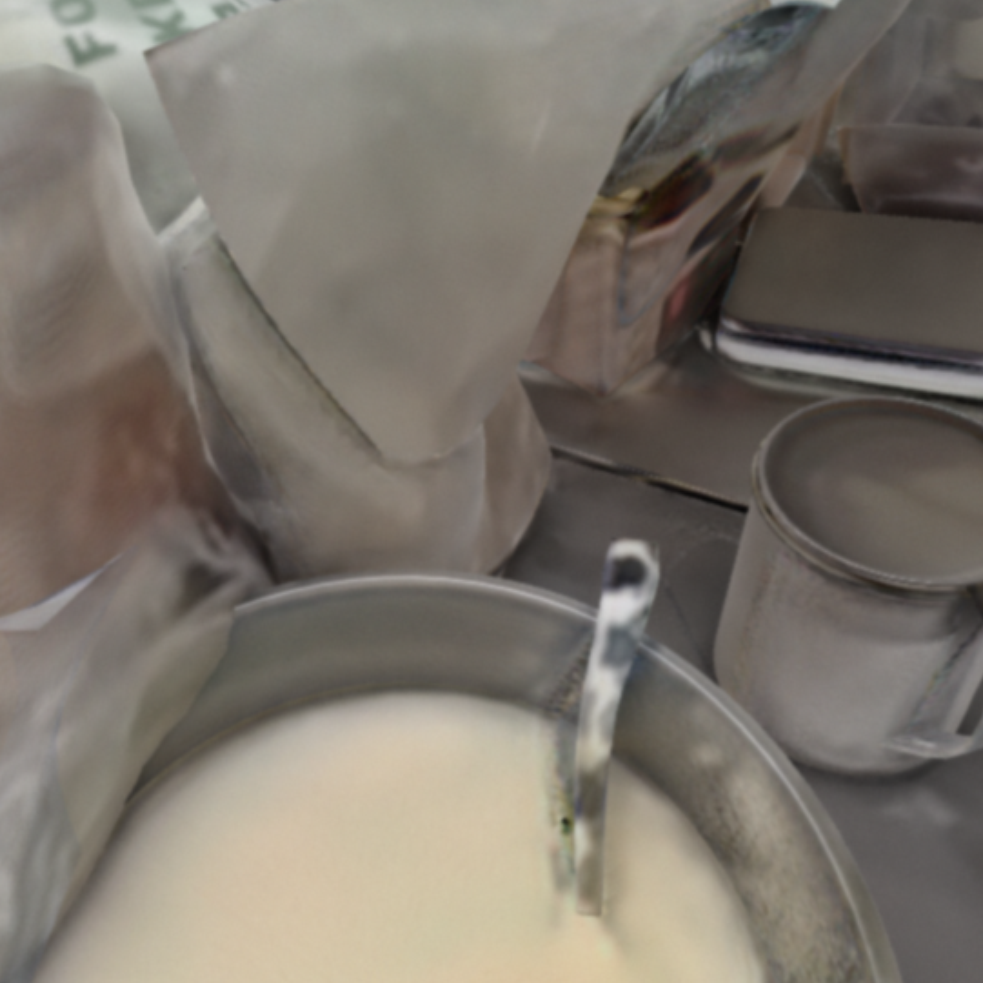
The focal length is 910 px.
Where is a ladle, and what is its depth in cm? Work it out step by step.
Pixel: (622, 593)
Opposite edges: (576, 899), (636, 539)
Size in the image = sqrt((636 - 576)**2 + (899 - 539)**2) = 365 px
Actual size ~ 10.5 cm
Distance = focal length * actual size / size in the image = 910 * 10.5 / 365 = 26.2 cm
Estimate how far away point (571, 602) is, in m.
0.285
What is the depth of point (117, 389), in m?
0.237
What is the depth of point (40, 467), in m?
0.216
